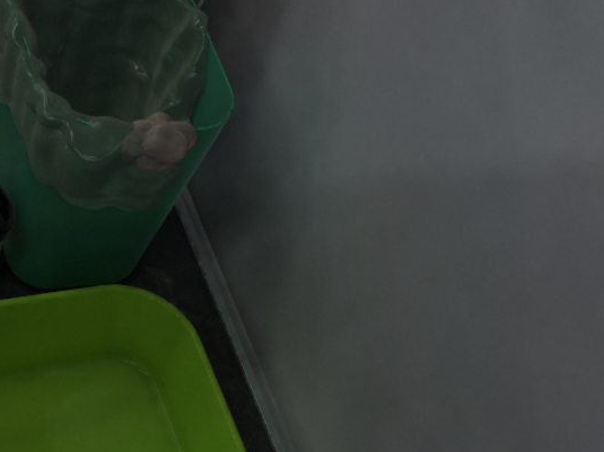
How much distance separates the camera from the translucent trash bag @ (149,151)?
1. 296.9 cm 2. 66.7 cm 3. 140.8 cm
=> 2. 66.7 cm
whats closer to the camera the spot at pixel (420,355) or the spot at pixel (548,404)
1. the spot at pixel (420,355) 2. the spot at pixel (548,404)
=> 2. the spot at pixel (548,404)
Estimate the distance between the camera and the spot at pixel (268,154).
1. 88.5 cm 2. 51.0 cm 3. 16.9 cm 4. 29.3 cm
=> 1. 88.5 cm
